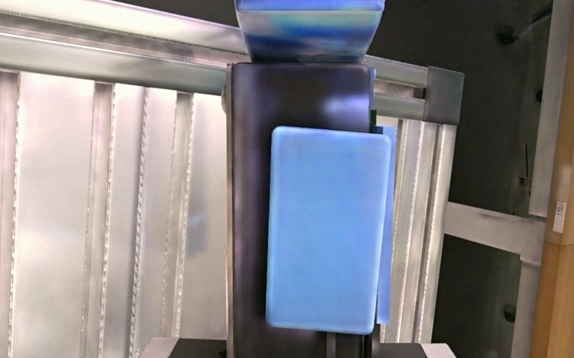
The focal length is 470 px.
Between the spot at pixel (430, 194) and the spot at pixel (263, 93), the lens is nearest to the spot at pixel (263, 93).
Between the spot at pixel (430, 194) and the spot at pixel (263, 93), the distance is 33.3 centimeters.
Of the spot at pixel (22, 313) and the spot at pixel (475, 35), the camera is closer to the spot at pixel (22, 313).
